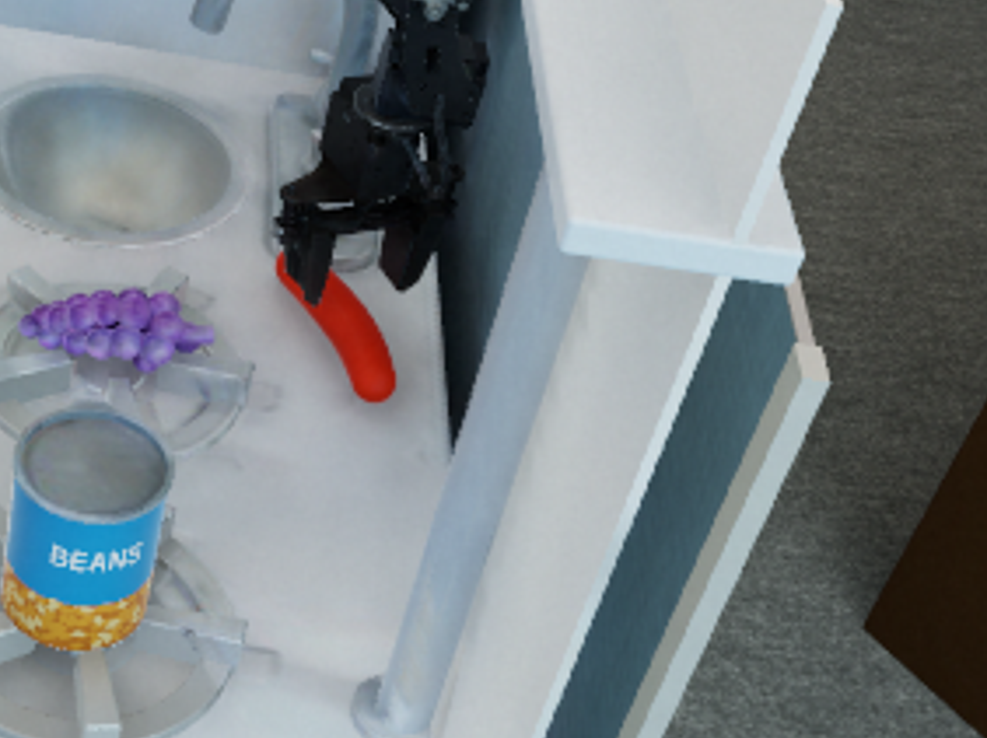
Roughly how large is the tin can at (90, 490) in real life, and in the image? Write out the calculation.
Actual size ≈ 10.1 cm
Opposite edges: (74, 649), (100, 402)
Size in the image = √((100 - 74)² + (649 - 402)²) = 248 px
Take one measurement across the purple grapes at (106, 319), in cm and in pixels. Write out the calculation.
Actual size ≈ 8.1 cm
Opposite edges: (43, 304), (209, 345)
Size in the image = √((209 - 43)² + (345 - 304)²) = 171 px
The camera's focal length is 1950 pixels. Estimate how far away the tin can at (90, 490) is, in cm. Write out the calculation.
Depth = focal length · actual size / size in the image = 1950 · 10.1 / 248 = 79.4 cm
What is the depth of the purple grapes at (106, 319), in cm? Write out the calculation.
Depth = focal length · actual size / size in the image = 1950 · 8.1 / 171 = 92.4 cm
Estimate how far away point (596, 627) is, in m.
0.763
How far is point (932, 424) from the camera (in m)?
1.868
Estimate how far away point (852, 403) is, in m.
1.868
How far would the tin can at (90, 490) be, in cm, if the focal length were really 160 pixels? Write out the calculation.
Depth = focal length · actual size / size in the image = 160 · 10.1 / 248 = 6.5 cm
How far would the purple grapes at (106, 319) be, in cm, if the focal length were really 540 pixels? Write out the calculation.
Depth = focal length · actual size / size in the image = 540 · 8.1 / 171 = 25.6 cm
